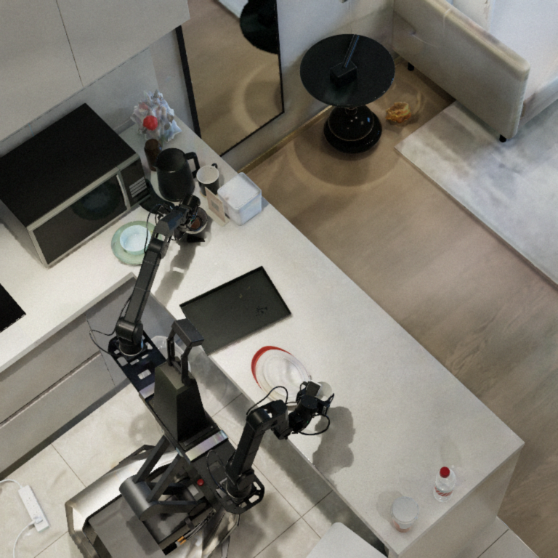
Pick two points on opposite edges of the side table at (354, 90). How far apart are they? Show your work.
Actual size ~ 36.0 cm
Edges: (324, 103), (395, 74)
Apparent size = sqrt((395 - 324)**2 + (103 - 74)**2) = 77 px
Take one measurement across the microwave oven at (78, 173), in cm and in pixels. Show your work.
Actual size ~ 56.0 cm
Edges: (6, 224), (125, 141)
Apparent size = sqrt((125 - 6)**2 + (224 - 141)**2) = 145 px
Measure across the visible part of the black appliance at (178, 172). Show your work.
Actual size ~ 17.3 cm
Edges: (157, 179), (199, 167)
Apparent size = sqrt((199 - 157)**2 + (179 - 167)**2) = 44 px
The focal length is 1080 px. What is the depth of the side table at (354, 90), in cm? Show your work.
Depth = focal length * actual size / apparent size = 1080 * 36.0 / 77 = 504.9 cm
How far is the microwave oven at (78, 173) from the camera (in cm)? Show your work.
Depth = focal length * actual size / apparent size = 1080 * 56.0 / 145 = 417.1 cm
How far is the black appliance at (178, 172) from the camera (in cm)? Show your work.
Depth = focal length * actual size / apparent size = 1080 * 17.3 / 44 = 424.6 cm
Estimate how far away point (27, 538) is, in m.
4.51
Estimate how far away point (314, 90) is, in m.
4.92
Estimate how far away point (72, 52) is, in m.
3.52
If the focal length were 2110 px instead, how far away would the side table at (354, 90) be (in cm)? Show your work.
Depth = focal length * actual size / apparent size = 2110 * 36.0 / 77 = 986.5 cm
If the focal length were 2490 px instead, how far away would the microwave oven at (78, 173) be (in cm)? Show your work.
Depth = focal length * actual size / apparent size = 2490 * 56.0 / 145 = 961.7 cm
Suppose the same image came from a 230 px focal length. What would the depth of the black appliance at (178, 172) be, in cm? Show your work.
Depth = focal length * actual size / apparent size = 230 * 17.3 / 44 = 90.4 cm
